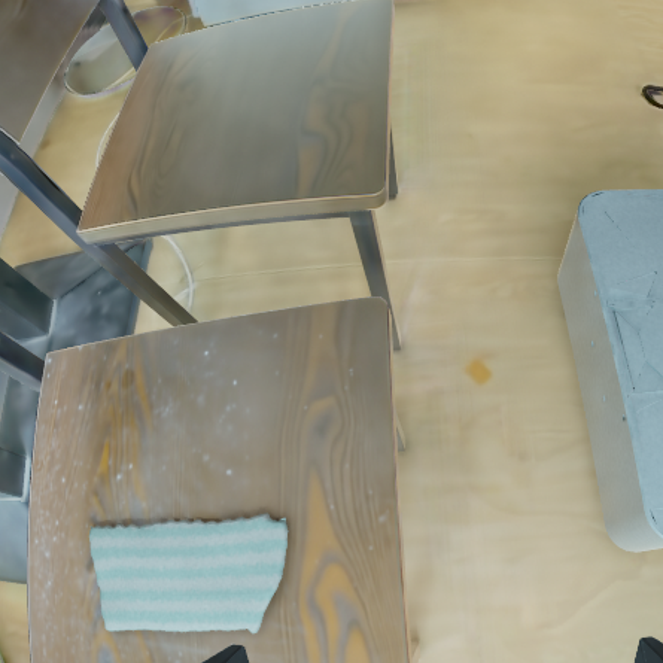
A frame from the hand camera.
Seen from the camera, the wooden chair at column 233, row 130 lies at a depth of 639 millimetres.
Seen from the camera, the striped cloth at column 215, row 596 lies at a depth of 413 millimetres.
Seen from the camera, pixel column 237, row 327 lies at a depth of 517 millimetres.
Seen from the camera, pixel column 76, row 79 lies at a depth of 1466 millimetres.
